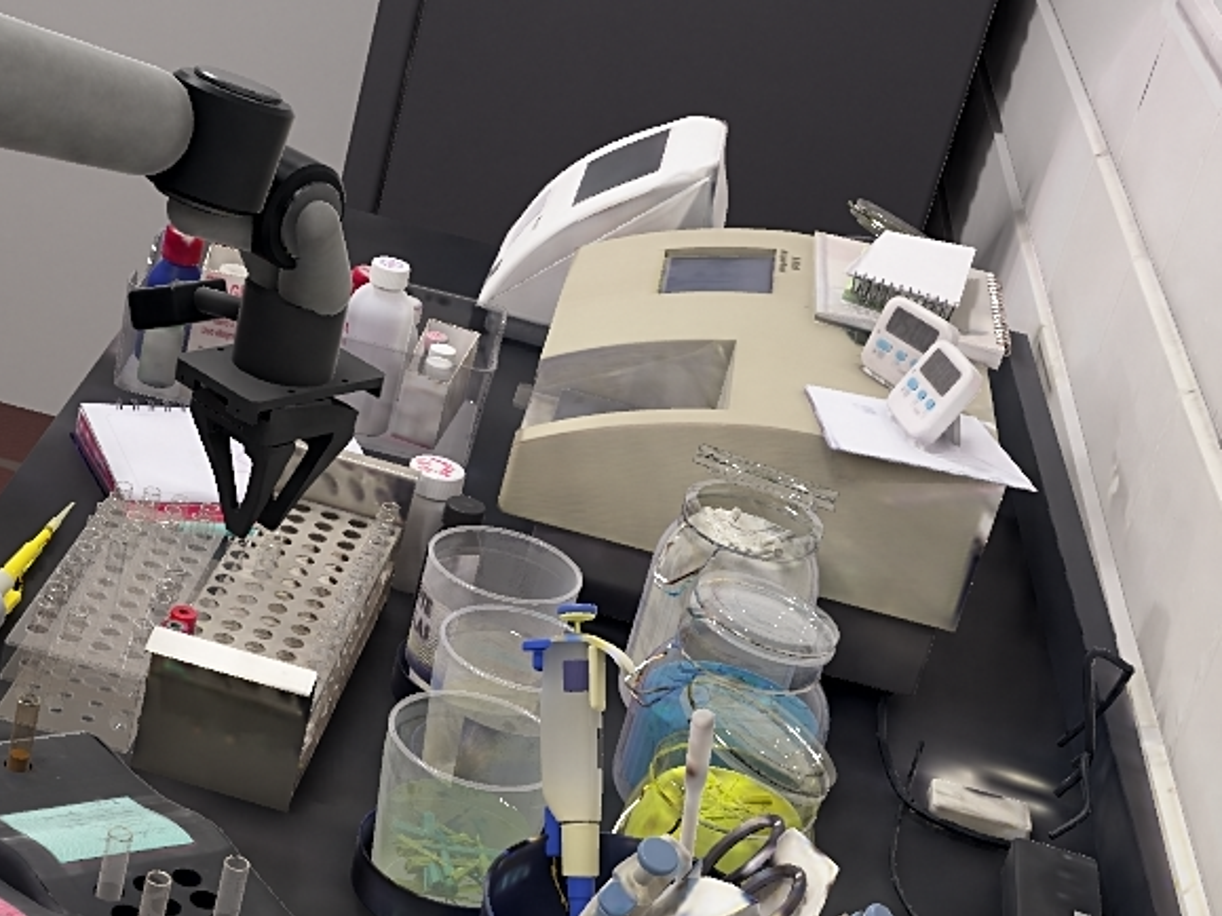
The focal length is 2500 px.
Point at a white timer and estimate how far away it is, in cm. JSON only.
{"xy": [929, 395], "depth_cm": 166.2}
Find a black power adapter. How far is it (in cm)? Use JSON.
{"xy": [1066, 895], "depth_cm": 148.8}
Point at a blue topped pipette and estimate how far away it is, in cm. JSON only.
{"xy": [579, 765], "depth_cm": 121.1}
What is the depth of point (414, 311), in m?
1.986
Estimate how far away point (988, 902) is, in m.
1.518
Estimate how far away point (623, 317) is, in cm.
187.2
